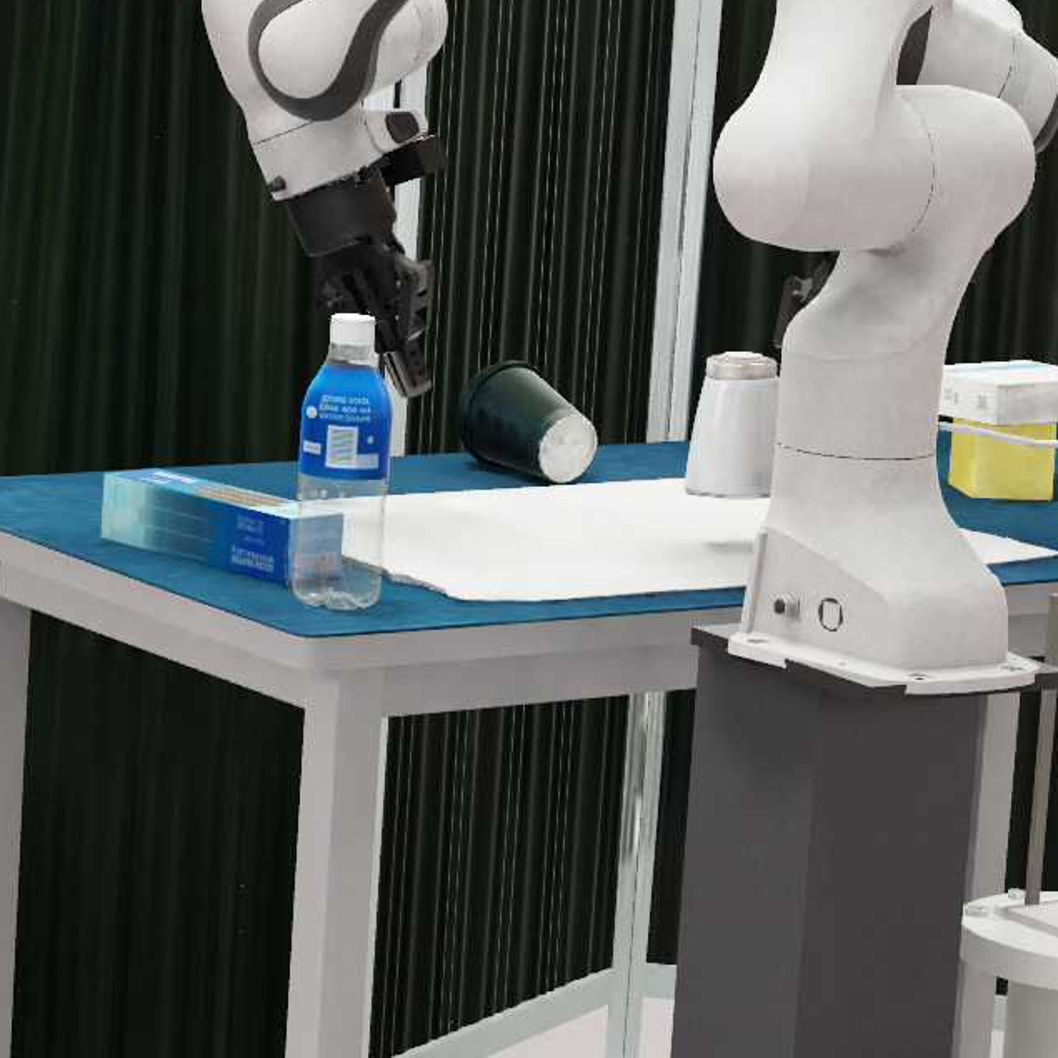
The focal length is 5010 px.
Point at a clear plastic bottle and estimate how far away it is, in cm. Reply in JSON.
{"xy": [350, 405], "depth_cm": 347.9}
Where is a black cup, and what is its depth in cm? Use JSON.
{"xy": [515, 437], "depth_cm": 409.1}
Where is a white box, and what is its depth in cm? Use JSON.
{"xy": [990, 385], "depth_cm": 410.2}
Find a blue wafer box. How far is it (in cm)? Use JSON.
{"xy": [239, 520], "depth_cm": 361.4}
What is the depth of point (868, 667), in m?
3.36
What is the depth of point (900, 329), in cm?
339.2
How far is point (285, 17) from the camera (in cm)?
359.6
